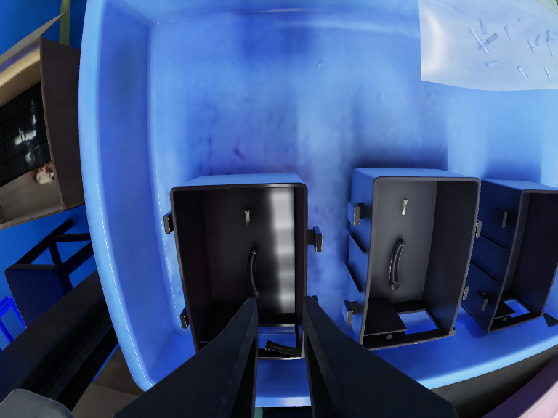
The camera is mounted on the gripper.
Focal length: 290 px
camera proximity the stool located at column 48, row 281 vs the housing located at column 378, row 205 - the housing
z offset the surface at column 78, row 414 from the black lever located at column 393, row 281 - 13 inches
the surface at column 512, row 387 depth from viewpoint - 8 inches
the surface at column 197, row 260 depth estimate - 8 inches
